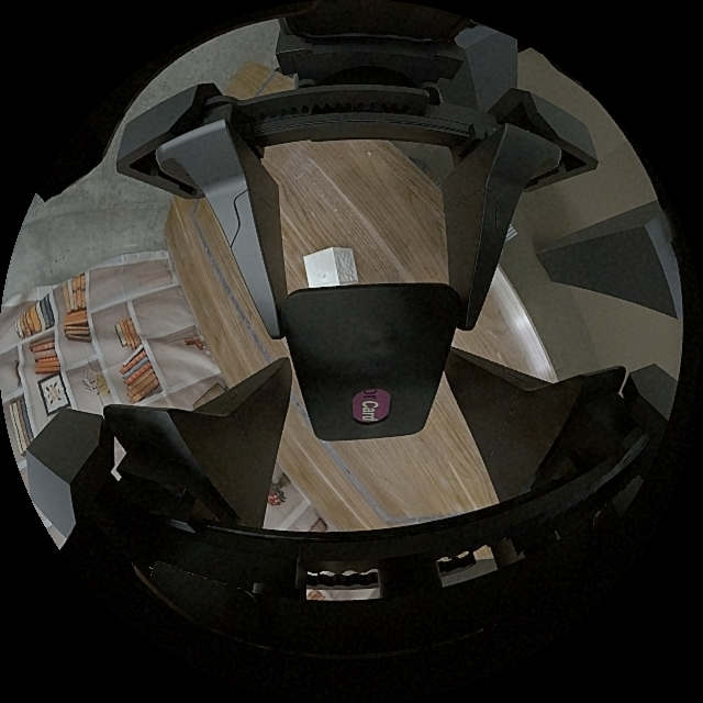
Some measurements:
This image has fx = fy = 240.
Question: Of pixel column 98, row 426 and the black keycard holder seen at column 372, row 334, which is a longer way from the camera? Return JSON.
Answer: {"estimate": "black keycard holder seen at column 372, row 334"}

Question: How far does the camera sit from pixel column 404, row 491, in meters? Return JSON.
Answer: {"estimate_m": 0.448}

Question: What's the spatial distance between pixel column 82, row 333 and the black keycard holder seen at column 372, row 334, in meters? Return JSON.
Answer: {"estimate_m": 0.894}

